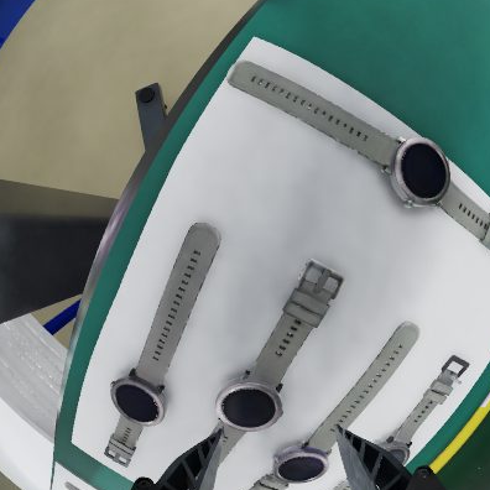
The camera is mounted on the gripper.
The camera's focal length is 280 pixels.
L/R of the white mat at (x=337, y=220) w.r.t. gripper ... Right
hand-cam up/down offset from the gripper's centerline to the grey watch at (x=293, y=470) ... 3.5 inches down
the white mat at (x=337, y=220) above/below tool axis (wrist cam) ... 4.3 inches up
the grey watch at (x=293, y=470) left or right of hand ... Right
